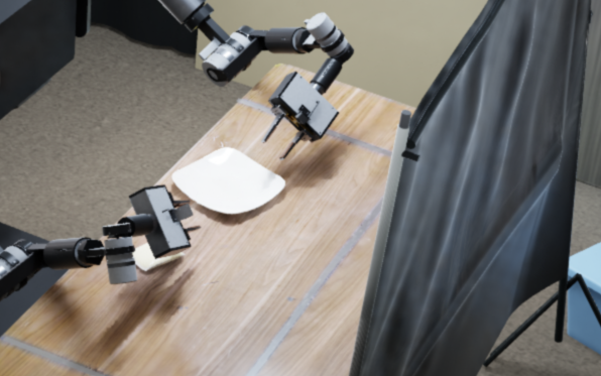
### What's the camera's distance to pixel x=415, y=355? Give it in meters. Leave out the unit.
3.92

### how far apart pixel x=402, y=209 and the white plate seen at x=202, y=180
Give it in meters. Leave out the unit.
1.21

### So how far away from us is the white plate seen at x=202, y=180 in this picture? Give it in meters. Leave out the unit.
4.36

